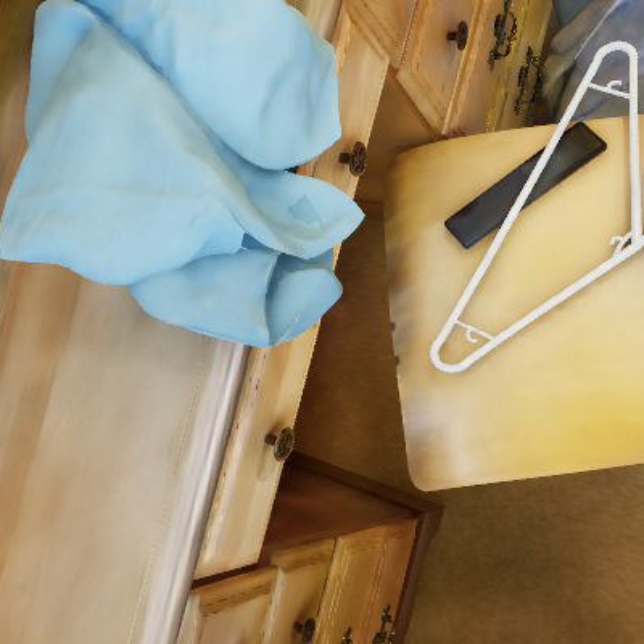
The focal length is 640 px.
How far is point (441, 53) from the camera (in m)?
0.746
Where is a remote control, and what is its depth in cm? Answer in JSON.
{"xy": [503, 194], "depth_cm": 74.4}
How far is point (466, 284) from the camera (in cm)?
75.9
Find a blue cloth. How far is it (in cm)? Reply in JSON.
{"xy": [132, 118], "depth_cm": 45.6}
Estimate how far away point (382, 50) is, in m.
0.629
